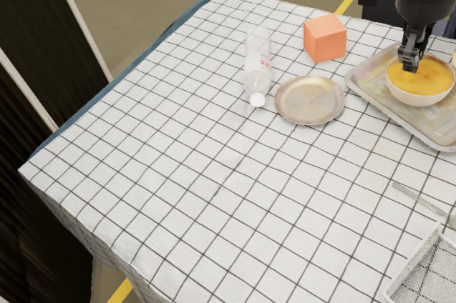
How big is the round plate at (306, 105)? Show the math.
Actual size ≈ 13.5 cm
Edges: (274, 100), (344, 100)
Size in the image = 344 − 274 = 70 px
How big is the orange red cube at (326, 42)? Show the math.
Actual size ≈ 9.5 cm
Edges: (320, 16), (330, 59)
Size in the image = √((330 − 320)² + (59 − 16)²) = 44 px
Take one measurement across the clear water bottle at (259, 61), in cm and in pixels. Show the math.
Actual size ≈ 5.3 cm
Edges: (244, 61), (270, 61)
Size in the image = 270 − 244 = 26 px
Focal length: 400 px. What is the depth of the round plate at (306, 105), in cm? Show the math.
Depth = focal length × actual size ÷ size in the image = 400 × 13.5 ÷ 70 = 77.1 cm
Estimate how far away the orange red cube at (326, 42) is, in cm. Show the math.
Depth = focal length × actual size ÷ size in the image = 400 × 9.5 ÷ 44 = 86.4 cm
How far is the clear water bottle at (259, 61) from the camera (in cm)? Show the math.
Depth = focal length × actual size ÷ size in the image = 400 × 5.3 ÷ 26 = 81.5 cm
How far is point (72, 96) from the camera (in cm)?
122.5
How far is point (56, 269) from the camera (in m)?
0.941
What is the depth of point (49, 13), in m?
1.112
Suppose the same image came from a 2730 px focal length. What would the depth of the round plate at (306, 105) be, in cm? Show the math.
Depth = focal length × actual size ÷ size in the image = 2730 × 13.5 ÷ 70 = 526.5 cm
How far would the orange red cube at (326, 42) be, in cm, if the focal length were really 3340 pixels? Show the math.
Depth = focal length × actual size ÷ size in the image = 3340 × 9.5 ÷ 44 = 721.1 cm
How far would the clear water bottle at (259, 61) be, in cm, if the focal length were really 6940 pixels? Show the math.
Depth = focal length × actual size ÷ size in the image = 6940 × 5.3 ÷ 26 = 1414.7 cm
